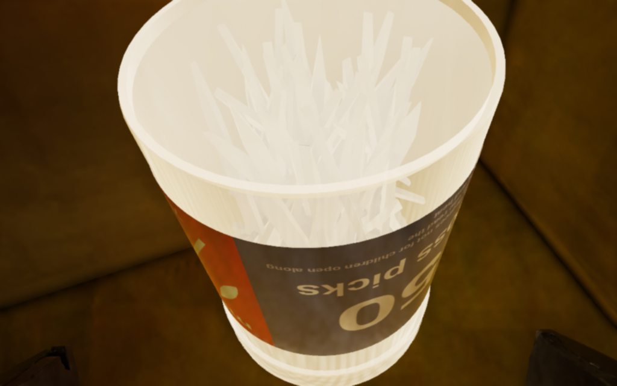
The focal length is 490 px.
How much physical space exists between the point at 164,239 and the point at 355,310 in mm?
86

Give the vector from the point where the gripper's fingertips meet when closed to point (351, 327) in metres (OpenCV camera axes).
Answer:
(0.010, -0.007, 0.002)

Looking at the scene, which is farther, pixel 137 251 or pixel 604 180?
pixel 137 251

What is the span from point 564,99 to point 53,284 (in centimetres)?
16.1

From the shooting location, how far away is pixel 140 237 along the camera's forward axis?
15.3cm

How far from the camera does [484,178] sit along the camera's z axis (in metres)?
0.174

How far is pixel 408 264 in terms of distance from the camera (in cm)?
8.5

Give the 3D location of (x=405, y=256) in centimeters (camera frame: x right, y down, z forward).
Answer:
(1.6, 1.1, 8.1)

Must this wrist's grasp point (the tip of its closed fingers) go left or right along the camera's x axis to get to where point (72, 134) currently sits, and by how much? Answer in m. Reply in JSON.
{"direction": "left", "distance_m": 0.056}

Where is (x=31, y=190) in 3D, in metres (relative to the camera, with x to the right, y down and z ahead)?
(-0.072, -0.001, 0.127)

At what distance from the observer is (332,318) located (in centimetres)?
9.3

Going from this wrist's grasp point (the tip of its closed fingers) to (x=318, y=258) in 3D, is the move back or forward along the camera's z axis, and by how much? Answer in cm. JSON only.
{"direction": "back", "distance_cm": 2.2}

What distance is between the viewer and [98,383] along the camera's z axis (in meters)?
0.138

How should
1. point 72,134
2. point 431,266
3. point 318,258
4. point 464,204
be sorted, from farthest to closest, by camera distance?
1. point 464,204
2. point 72,134
3. point 431,266
4. point 318,258

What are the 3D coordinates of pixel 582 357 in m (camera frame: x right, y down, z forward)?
(0.045, 0.027, 0.080)

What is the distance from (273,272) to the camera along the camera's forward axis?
79mm

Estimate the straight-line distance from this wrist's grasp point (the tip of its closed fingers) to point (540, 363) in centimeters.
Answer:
4.5

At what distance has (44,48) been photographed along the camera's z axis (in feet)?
0.339

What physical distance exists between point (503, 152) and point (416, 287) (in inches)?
3.40

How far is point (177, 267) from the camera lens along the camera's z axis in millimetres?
160

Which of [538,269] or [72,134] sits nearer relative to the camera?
[72,134]

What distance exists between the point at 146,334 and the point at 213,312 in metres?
0.021

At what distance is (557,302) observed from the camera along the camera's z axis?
0.472 feet

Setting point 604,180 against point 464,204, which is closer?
point 604,180

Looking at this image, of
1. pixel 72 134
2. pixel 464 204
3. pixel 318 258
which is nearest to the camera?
pixel 318 258

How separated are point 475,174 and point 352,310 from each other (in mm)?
103

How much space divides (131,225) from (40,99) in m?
0.049
